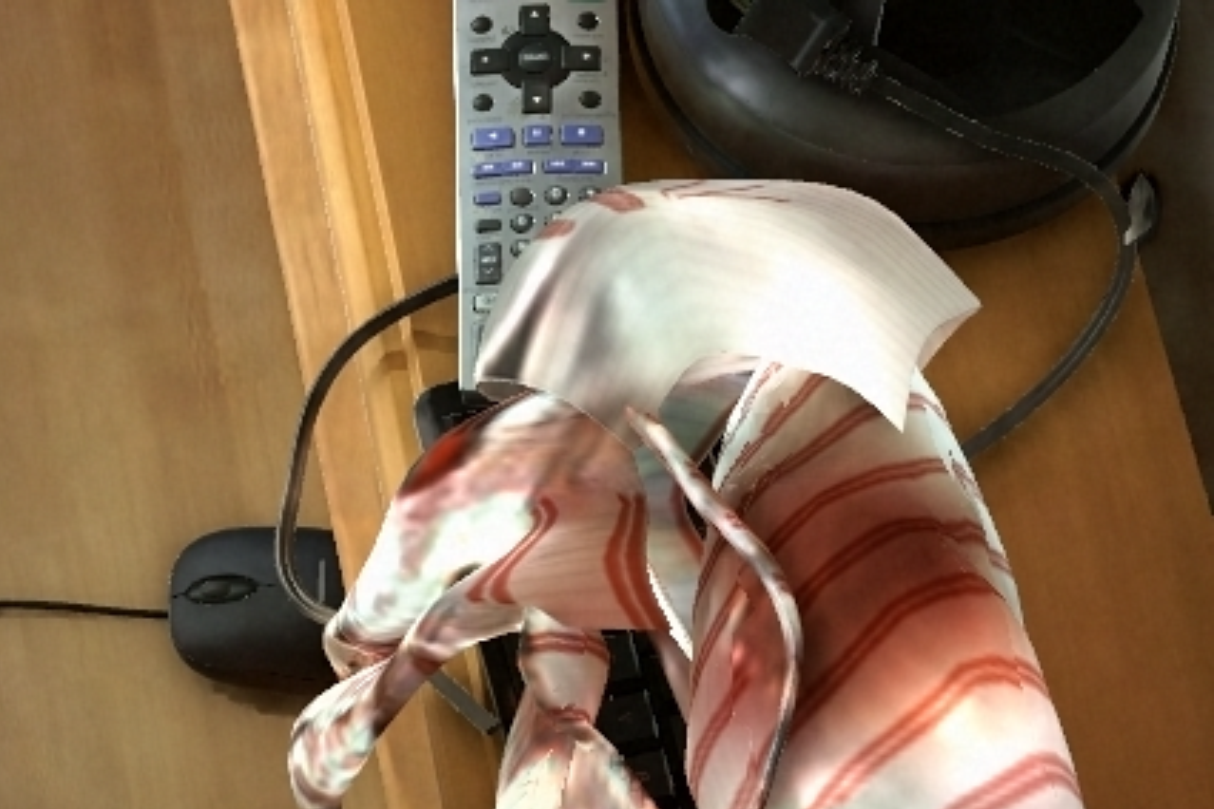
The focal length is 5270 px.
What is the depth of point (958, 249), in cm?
160.9
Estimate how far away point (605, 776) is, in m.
1.424
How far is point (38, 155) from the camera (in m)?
2.095
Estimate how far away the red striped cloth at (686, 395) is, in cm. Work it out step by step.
Actual size: about 15.4 cm
Edges: (686, 180), (686, 720)
Size in the image = 720 - 180 = 540 px
Distance from the camera = focal length * actual size / size in the image = 5270 * 15.4 / 540 = 150.3 cm
